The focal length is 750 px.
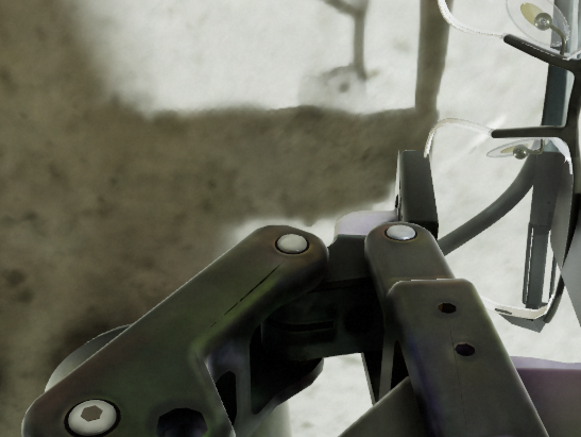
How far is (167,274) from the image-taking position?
9.12 inches

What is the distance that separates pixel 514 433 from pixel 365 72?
13.4cm

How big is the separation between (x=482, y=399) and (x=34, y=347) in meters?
0.193

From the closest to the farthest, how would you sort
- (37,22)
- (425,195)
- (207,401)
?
(207,401) → (425,195) → (37,22)

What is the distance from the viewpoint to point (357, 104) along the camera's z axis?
20.3cm

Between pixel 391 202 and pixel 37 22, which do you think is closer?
pixel 37 22

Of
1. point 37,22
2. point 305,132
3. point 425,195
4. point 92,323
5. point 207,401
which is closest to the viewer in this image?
point 207,401

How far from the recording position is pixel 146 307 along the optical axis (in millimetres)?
238

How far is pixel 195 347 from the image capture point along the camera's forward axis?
100 millimetres

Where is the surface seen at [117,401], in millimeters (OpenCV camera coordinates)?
(-21, 22, 90)

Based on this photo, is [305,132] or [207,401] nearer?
[207,401]

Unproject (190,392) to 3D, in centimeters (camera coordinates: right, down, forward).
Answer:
(-1.2, 2.1, 9.2)

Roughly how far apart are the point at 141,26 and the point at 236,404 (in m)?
0.109

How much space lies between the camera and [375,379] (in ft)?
0.419

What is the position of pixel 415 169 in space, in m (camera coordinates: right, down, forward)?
(0.026, -0.010, 0.157)

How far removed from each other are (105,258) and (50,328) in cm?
3.4

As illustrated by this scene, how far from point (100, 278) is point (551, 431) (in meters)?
0.167

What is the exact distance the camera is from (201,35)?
190 mm

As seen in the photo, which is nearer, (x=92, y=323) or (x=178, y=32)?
(x=178, y=32)

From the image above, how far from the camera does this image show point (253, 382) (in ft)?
0.417

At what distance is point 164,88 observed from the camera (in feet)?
0.646

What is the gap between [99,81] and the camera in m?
0.195

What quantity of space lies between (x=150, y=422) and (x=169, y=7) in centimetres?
12.3
